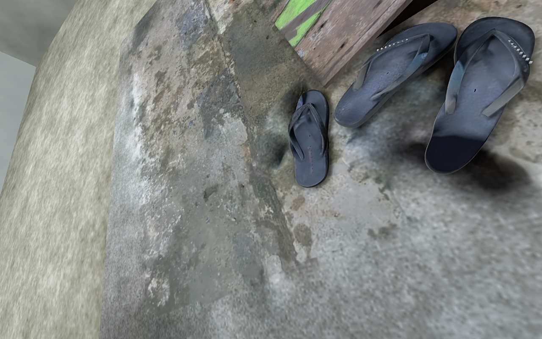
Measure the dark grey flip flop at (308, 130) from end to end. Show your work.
Actual span ~ 27.7 cm
Opposite edges: (308, 187), (309, 89)
Span in pixels = sqrt((309 - 308)**2 + (187 - 89)**2) = 98 px
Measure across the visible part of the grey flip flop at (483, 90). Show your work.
Actual span ~ 29.7 cm
Opposite edges: (461, 167), (504, 17)
Span in pixels = sqrt((504 - 461)**2 + (167 - 17)**2) = 156 px
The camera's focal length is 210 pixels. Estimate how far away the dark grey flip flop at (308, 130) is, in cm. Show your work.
Depth = focal length * actual span / span in pixels = 210 * 27.7 / 98 = 59.4 cm
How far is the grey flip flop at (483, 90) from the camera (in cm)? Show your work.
Depth = focal length * actual span / span in pixels = 210 * 29.7 / 156 = 40.0 cm
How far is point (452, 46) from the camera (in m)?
0.443
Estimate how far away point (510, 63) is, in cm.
37.7
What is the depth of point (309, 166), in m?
0.546
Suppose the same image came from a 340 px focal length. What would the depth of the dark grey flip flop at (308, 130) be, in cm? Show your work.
Depth = focal length * actual span / span in pixels = 340 * 27.7 / 98 = 96.1 cm
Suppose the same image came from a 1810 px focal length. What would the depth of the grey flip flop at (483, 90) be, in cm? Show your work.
Depth = focal length * actual span / span in pixels = 1810 * 29.7 / 156 = 344.6 cm
